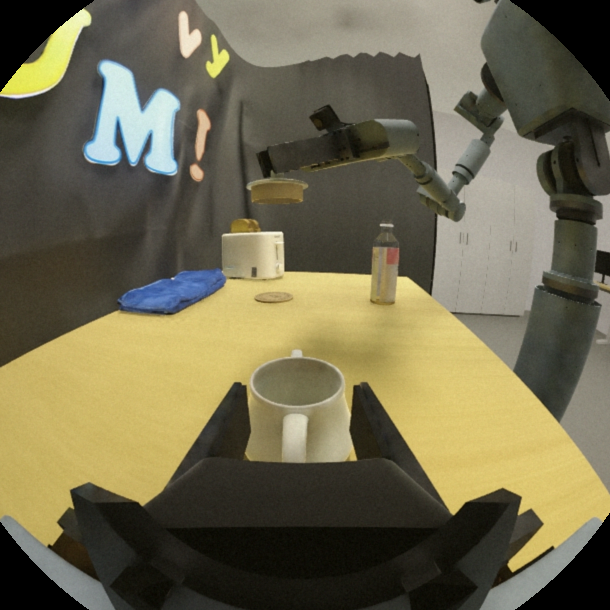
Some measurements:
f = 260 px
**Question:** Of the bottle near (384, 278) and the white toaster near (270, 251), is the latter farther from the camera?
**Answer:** Yes.

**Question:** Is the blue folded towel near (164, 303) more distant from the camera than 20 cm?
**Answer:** Yes.

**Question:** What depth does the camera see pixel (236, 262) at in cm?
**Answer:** 88.0

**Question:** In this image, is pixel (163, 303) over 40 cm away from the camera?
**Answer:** Yes.

